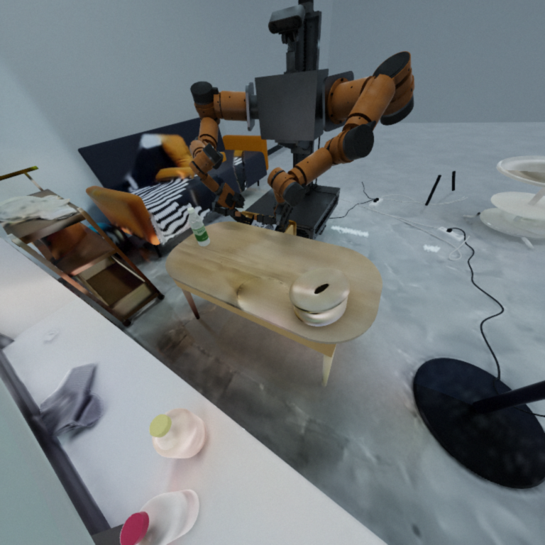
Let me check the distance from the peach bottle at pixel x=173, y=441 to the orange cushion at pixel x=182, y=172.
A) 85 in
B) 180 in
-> A
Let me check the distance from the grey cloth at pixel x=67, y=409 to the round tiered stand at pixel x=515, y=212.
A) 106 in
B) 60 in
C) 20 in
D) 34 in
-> A
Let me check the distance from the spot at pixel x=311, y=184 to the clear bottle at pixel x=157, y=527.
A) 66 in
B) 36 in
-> A
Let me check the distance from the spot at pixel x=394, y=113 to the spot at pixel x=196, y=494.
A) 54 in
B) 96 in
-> A
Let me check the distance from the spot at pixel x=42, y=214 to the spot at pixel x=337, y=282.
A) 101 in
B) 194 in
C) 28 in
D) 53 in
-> D
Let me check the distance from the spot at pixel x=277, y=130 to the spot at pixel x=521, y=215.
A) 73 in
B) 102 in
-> A
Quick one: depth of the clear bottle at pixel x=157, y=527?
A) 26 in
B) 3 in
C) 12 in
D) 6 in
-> C
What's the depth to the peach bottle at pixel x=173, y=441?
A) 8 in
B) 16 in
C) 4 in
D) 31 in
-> B
